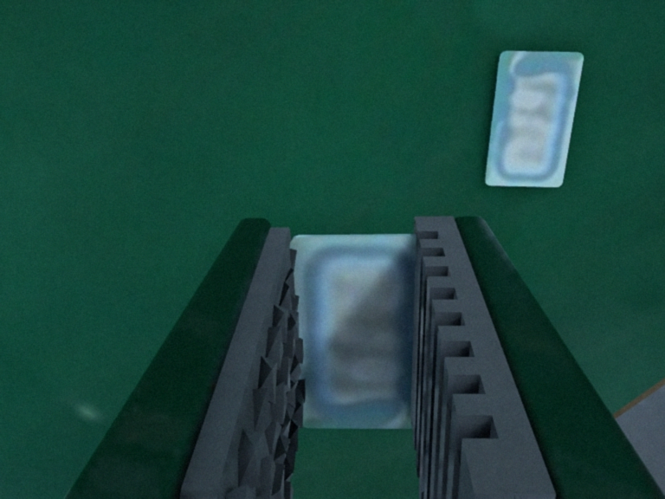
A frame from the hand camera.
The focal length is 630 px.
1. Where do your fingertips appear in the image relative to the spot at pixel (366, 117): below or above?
below
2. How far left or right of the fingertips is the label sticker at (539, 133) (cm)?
right by 3.3
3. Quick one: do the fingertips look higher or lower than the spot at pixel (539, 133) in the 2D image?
lower
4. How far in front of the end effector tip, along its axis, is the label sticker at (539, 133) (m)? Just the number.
0.054
